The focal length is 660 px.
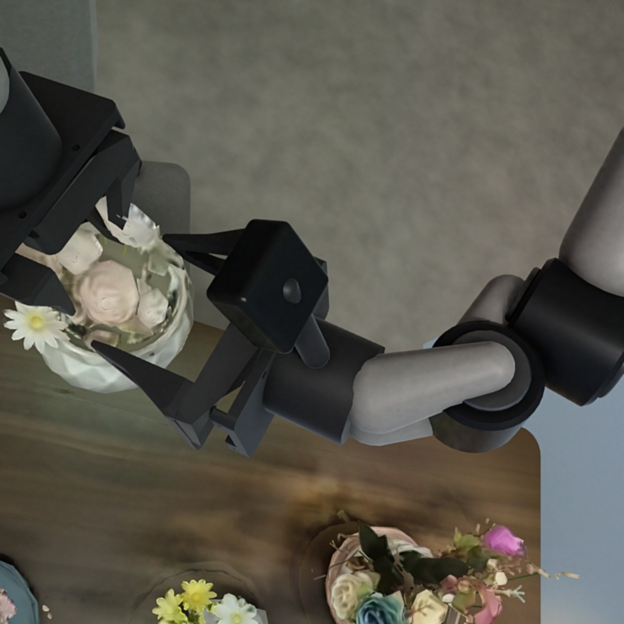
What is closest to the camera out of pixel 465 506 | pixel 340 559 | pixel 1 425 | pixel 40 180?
pixel 40 180

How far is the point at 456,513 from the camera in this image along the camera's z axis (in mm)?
690

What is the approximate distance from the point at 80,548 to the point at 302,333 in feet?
1.334

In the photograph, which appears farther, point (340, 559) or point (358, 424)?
point (340, 559)

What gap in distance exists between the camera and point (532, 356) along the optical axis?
324 millimetres

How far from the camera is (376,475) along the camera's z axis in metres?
0.676

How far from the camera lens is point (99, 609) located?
0.575 meters

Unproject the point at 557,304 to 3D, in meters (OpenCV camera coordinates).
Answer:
(0.123, -0.004, 0.328)

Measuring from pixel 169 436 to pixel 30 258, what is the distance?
0.313 meters

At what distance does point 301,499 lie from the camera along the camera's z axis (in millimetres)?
649

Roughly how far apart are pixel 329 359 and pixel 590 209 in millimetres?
156

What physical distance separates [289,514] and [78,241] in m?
0.386

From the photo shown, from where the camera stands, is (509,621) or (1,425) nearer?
(1,425)

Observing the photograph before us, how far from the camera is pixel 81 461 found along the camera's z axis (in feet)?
1.976

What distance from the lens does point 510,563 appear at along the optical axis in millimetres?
556

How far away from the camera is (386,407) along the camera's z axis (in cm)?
31.3

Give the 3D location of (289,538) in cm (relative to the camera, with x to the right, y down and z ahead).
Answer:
(-2.2, 21.9, 63.6)

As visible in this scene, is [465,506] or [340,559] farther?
[465,506]

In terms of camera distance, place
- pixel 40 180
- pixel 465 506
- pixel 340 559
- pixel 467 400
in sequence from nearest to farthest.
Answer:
pixel 40 180
pixel 467 400
pixel 340 559
pixel 465 506

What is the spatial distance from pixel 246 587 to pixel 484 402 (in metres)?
0.397

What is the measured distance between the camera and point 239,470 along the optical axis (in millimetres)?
639

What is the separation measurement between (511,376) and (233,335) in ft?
0.446

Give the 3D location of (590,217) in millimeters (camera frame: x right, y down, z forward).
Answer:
(143, -48, 337)
